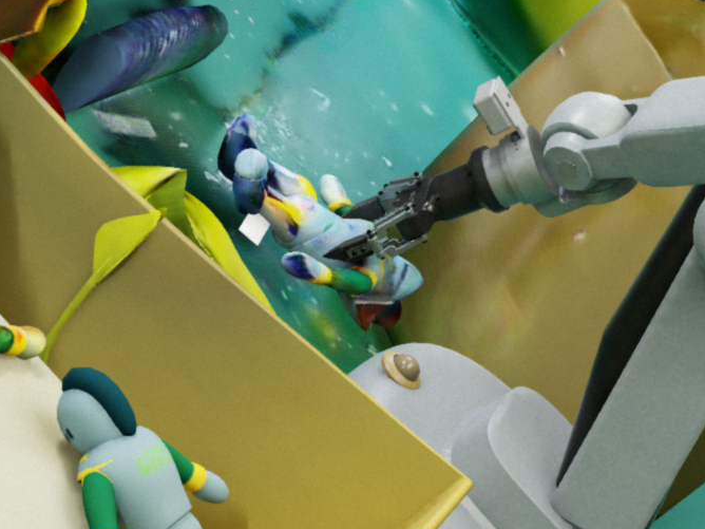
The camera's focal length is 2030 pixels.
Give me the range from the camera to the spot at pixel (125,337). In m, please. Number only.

1.79

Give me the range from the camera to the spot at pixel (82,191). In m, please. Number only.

1.77

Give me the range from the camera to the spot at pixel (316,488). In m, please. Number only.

1.76

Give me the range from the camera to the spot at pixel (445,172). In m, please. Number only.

2.05

